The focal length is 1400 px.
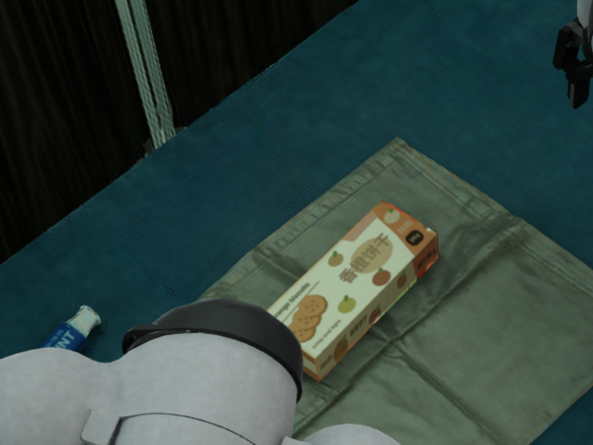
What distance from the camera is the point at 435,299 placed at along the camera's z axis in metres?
1.669

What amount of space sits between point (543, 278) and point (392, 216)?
19.5 centimetres

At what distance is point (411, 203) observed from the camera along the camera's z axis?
1.767m

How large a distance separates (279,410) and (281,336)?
5.1cm

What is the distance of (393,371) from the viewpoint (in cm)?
161.5

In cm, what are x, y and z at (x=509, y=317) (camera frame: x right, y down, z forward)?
(25.0, 11.2, 164.6)

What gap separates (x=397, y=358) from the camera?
1.625m

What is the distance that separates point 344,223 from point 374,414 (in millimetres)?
279

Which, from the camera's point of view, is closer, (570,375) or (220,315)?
(220,315)

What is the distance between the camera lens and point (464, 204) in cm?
175.8

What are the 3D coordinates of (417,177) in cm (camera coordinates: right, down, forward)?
(15.5, -5.8, 179.3)

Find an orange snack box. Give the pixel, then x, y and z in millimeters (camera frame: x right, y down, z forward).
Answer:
[371,252], at (89, 36, 1661)

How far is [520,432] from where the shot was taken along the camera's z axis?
155.0cm

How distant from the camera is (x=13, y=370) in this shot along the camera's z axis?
0.876m

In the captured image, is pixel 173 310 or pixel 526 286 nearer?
pixel 173 310

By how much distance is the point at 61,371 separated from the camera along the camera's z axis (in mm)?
879

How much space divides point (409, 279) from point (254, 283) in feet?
0.625

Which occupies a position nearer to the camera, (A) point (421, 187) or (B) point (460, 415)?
(B) point (460, 415)
